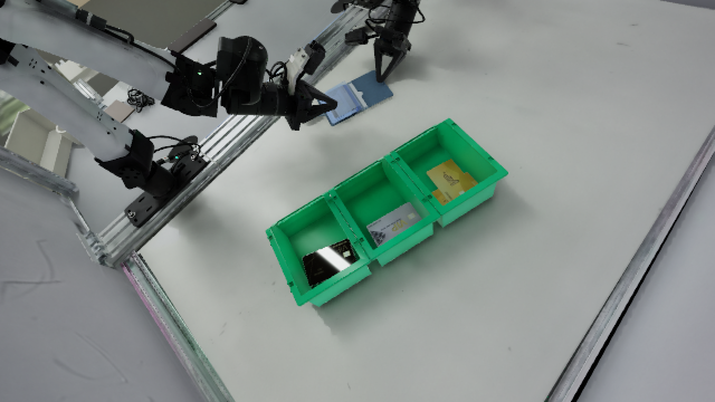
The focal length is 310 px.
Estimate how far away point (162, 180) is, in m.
0.655
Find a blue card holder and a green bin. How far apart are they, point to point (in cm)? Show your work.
Blue card holder: pixel (355, 99), depth ~ 69.4 cm
Green bin: pixel (291, 245), depth ~ 57.0 cm
Difference across the image ~ 33.0 cm
Depth difference = 69.4 - 57.0 = 12.4 cm
Distance = sqrt(difference across the image**2 + depth difference**2) = sqrt(33.0**2 + 12.4**2) = 35.3 cm
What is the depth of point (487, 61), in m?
0.678
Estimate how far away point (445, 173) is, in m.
0.562
